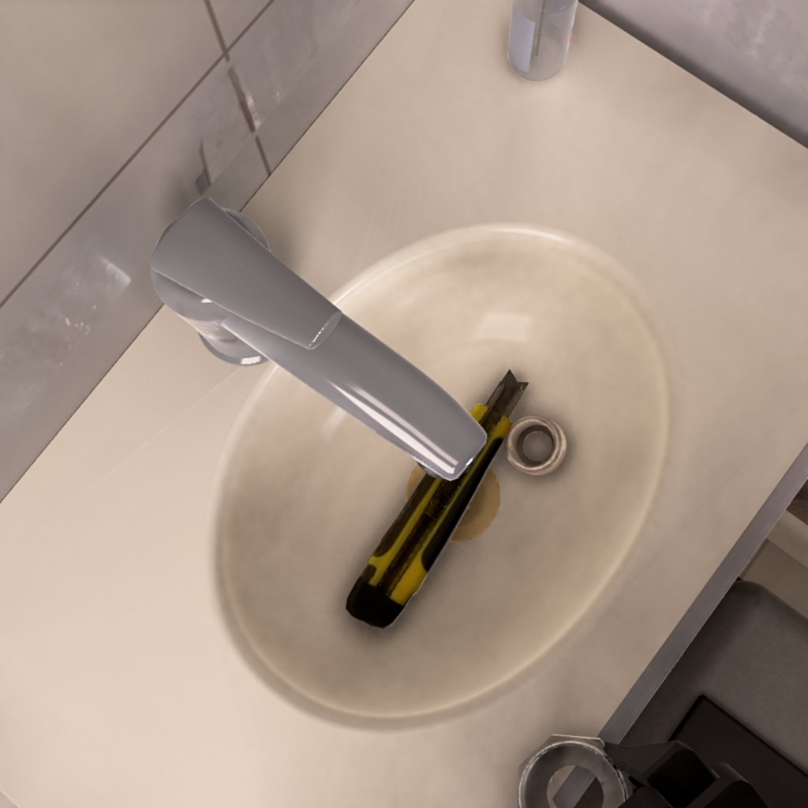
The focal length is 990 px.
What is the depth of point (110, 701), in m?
0.489
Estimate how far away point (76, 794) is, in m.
0.481
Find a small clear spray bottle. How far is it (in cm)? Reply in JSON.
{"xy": [533, 54], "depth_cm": 52.2}
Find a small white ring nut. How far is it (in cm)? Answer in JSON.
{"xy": [514, 438], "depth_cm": 59.5}
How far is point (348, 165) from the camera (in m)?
0.545
